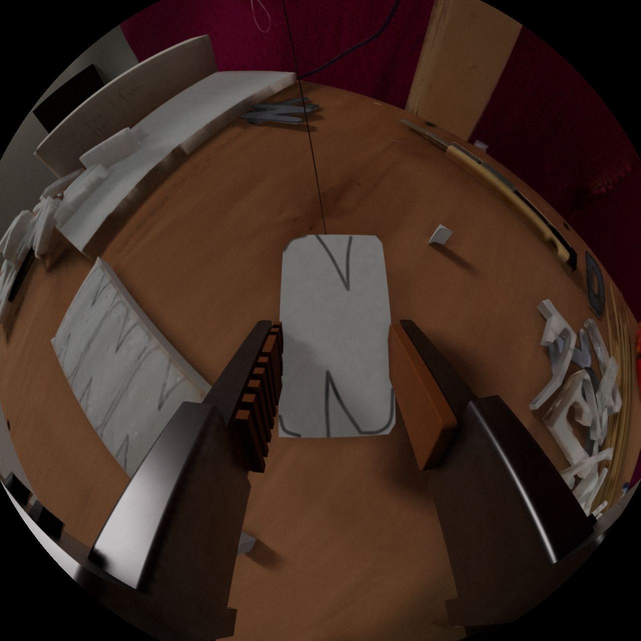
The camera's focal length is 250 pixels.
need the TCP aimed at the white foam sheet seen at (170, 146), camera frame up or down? Up.
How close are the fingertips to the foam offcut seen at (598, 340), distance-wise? About 18.8 cm.
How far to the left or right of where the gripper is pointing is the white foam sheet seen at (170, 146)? Left by 12.0 cm.
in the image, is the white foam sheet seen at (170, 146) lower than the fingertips No.
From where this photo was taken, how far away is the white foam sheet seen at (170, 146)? About 13.0 cm.
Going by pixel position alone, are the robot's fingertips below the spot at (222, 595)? No.
